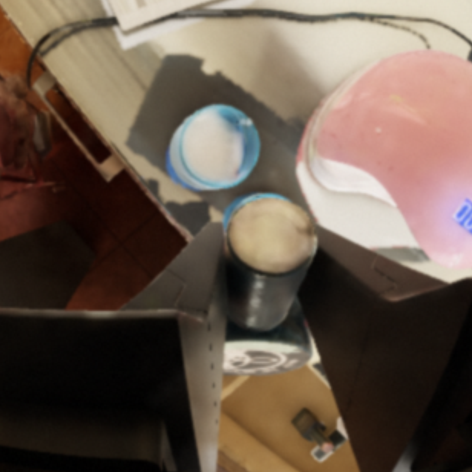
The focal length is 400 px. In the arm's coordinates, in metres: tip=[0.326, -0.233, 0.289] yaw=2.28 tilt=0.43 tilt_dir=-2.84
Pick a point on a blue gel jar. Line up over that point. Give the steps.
Blue gel jar: at (226, 154)
Where the gripper would land: (177, 211)
Error right in the image ≈ 0.029 m
Error up in the image ≈ 0.038 m
Image right, in the arm's axes = (cos(yaw), sin(yaw)) = (cos(2.28), sin(2.28)) = (-0.651, 0.759)
Image up, in the arm's axes = (-sin(yaw), cos(yaw)) = (-0.759, -0.651)
Move = error right × image right + error up × image up = 0.029 × (-0.651, 0.759) + 0.038 × (-0.759, -0.651) = (-0.048, -0.003) m
New position = tip + move = (0.326, -0.233) + (-0.048, -0.003) = (0.278, -0.236) m
Distance to move = √((-0.048)² + (-0.003)²) = 0.048 m
Lined up before the move (within 0.02 m)? 0.048 ≥ 0.02, so no
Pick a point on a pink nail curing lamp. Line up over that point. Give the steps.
Pink nail curing lamp: at (455, 160)
Where the gripper would land: (177, 211)
Error right in the image ≈ 0.180 m
Error up in the image ≈ 0.025 m
Image right, in the arm's axes = (cos(yaw), sin(yaw)) = (cos(2.28), sin(2.28)) = (-0.651, 0.759)
Image up, in the arm's axes = (-sin(yaw), cos(yaw)) = (-0.759, -0.651)
Move = error right × image right + error up × image up = 0.180 × (-0.651, 0.759) + 0.025 × (-0.759, -0.651) = (-0.136, 0.120) m
New position = tip + move = (0.326, -0.233) + (-0.136, 0.120) = (0.190, -0.113) m
Distance to move = √((-0.136)² + 0.120²) = 0.181 m
Lined up before the move (within 0.02 m)? 0.181 ≥ 0.02, so no
